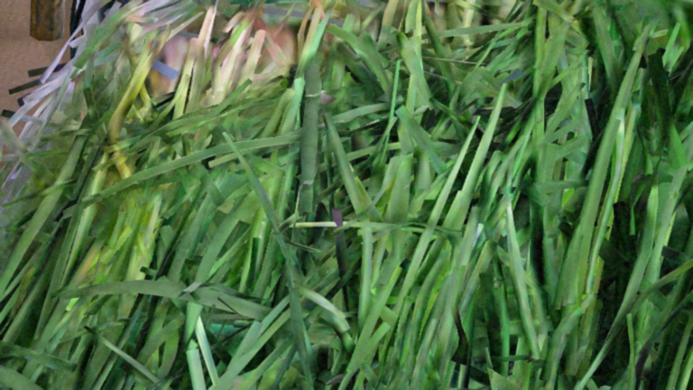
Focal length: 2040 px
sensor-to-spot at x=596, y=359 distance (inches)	21.8
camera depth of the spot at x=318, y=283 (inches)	24.1
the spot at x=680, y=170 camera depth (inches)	24.0
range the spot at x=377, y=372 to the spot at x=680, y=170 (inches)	4.4
